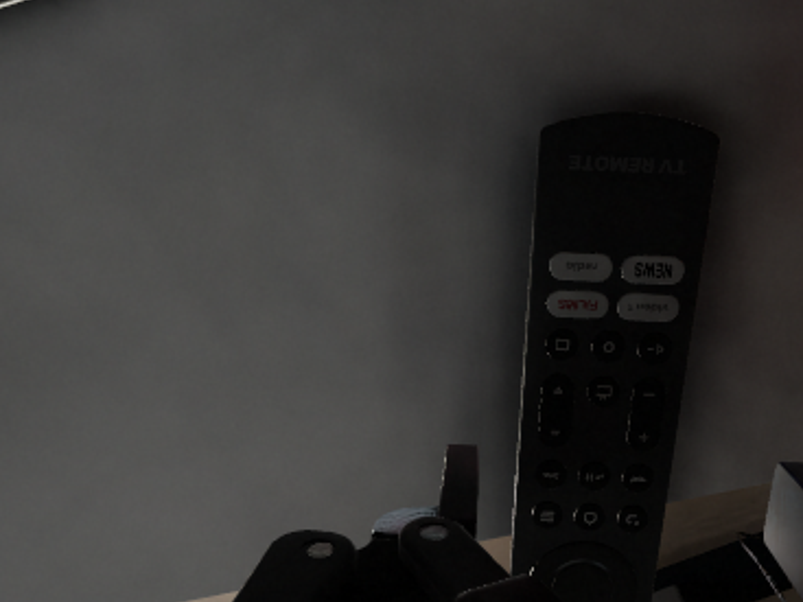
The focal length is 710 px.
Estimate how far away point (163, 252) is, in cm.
17.6
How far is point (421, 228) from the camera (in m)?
0.173
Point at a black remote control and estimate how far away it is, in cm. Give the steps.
Pixel: (611, 408)
Edges: (523, 363), (684, 387)
Size in the image = sqrt((684 - 523)**2 + (387 - 363)**2) = 163 px
True size ~ 3.9 cm
Depth = focal length * true size / size in the image = 710 * 3.9 / 163 = 17.0 cm
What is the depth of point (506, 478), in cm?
19.6
